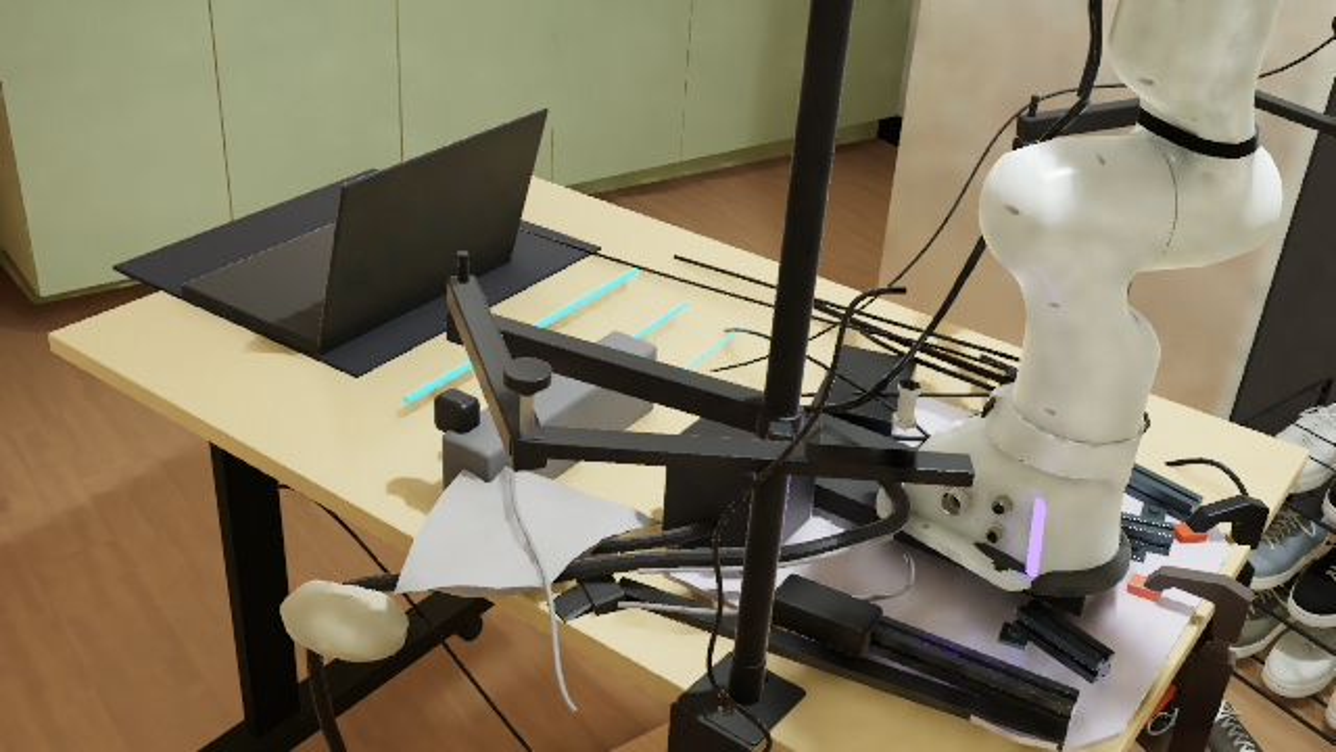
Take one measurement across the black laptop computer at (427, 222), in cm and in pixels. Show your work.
Physical size ≈ 40.6 cm
Edge pixels: (234, 319), (534, 169)
Size in pixels = √((534 - 234)² + (319 - 169)²) = 335 px
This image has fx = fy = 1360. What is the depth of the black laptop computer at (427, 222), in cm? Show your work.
Depth = focal length · physical size / size in pixels = 1360 · 40.6 / 335 = 164.8 cm
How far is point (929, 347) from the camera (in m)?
1.560
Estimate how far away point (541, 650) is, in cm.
232.7
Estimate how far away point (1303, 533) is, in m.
2.320
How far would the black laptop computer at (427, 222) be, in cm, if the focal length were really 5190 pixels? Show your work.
Depth = focal length · physical size / size in pixels = 5190 · 40.6 / 335 = 629.0 cm
